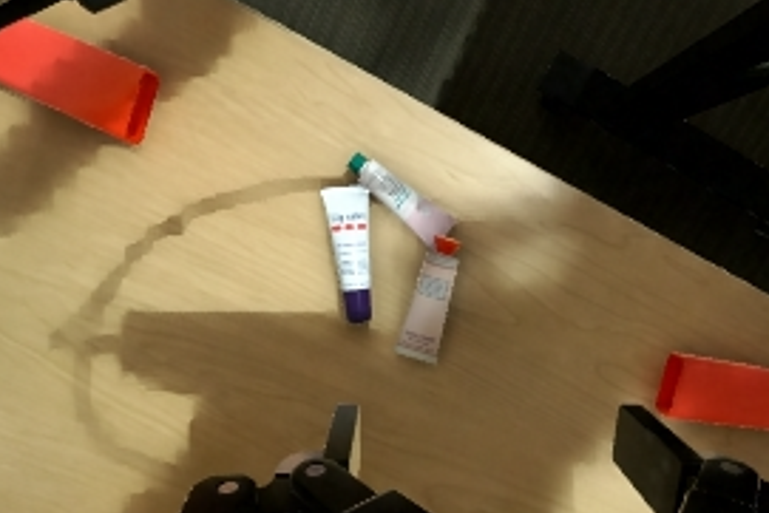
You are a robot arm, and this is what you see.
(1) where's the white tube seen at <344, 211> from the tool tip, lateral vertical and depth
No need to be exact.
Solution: Estimate: 6 cm to the left, 7 cm up and 14 cm forward.
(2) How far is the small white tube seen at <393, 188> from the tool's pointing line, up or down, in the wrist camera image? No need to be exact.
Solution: Looks like 8 cm up.
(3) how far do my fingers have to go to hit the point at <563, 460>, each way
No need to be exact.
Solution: The fingertips need to go 8 cm to the right, 10 cm down and 14 cm forward.
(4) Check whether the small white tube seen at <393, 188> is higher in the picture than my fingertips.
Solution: Yes.
